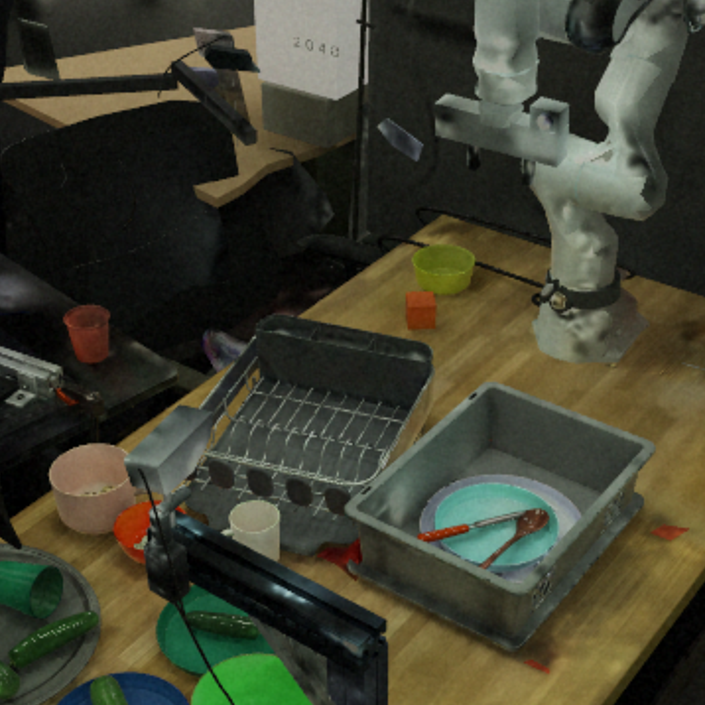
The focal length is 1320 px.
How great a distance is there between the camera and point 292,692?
5.503 feet

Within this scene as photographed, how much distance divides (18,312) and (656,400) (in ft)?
3.78

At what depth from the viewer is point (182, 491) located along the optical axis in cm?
129.2

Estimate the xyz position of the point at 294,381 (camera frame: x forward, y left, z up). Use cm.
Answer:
(221.7, 9.7, -4.8)

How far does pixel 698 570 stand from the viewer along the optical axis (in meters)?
1.91

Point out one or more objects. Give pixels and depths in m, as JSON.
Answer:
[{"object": "gray bin", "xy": [448, 581], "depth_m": 1.801}, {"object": "dish rack", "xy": [345, 357], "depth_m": 2.147}, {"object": "green cup", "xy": [30, 585], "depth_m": 1.792}]

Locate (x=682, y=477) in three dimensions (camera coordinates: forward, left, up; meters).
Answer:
(2.088, -0.519, -0.197)

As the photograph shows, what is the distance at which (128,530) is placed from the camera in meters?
1.96

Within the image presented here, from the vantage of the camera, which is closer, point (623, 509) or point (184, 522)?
point (184, 522)

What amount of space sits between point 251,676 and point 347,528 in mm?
328

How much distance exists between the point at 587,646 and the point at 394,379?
1.832ft

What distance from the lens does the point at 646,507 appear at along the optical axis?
202.8 centimetres

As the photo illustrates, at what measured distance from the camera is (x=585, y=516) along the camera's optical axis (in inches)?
71.90

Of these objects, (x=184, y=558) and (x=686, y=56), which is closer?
(x=184, y=558)

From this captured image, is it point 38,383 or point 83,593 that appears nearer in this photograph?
point 83,593

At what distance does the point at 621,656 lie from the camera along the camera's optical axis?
1.77 meters

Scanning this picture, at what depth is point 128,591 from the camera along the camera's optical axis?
1881 millimetres

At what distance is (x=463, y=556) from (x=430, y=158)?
1232 mm
